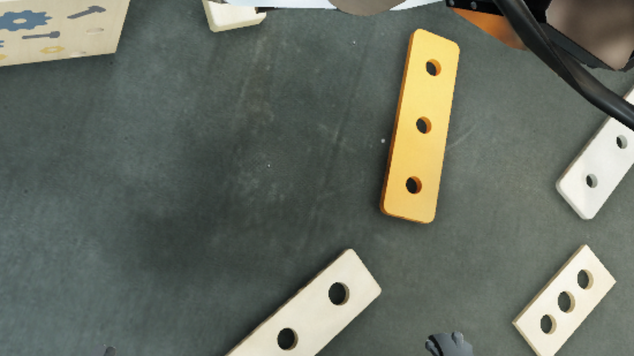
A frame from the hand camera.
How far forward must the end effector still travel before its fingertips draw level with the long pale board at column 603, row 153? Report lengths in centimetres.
25
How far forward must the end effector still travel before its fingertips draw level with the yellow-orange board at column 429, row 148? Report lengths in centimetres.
22
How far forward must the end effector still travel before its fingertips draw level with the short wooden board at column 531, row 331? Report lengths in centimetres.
15
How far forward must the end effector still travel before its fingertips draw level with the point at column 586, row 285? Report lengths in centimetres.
18
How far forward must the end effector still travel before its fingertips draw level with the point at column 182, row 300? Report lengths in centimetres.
13
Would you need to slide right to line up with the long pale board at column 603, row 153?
yes
